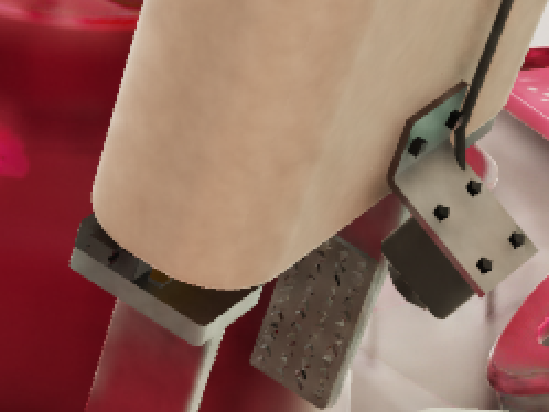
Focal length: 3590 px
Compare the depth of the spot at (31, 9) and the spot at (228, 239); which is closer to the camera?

the spot at (228, 239)

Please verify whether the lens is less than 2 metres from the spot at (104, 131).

yep

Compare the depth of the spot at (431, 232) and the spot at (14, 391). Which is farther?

the spot at (14, 391)

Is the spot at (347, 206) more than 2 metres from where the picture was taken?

nope

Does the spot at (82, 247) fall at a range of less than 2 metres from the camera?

yep

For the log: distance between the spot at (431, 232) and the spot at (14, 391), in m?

0.179 metres

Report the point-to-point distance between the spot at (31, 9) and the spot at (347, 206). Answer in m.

0.142 metres

